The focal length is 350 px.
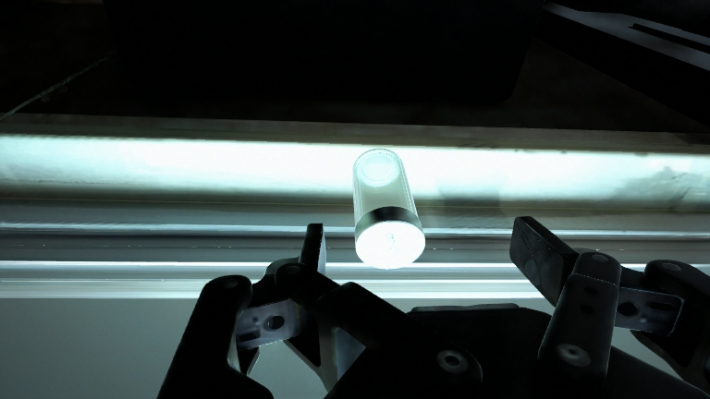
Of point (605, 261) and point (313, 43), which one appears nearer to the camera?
point (605, 261)

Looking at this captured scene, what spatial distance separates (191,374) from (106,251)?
261 mm

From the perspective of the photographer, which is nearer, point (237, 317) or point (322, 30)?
point (237, 317)

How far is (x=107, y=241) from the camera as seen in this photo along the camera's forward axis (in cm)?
28.7

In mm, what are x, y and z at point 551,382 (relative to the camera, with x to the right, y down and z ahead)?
(39, 37, 70)

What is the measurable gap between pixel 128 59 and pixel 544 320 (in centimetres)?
48.4

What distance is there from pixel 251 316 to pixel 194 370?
0.031 metres

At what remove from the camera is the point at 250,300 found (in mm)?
105

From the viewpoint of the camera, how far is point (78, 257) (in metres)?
0.272

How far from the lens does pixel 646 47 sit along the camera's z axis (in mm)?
406

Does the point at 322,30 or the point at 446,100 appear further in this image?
the point at 446,100

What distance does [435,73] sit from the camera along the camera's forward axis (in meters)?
0.436

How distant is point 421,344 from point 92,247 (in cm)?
30.3

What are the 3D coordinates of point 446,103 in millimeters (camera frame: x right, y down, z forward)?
(121, -127, 468)

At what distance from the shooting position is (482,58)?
428mm

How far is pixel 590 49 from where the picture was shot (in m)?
0.490

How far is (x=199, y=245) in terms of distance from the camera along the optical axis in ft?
0.949
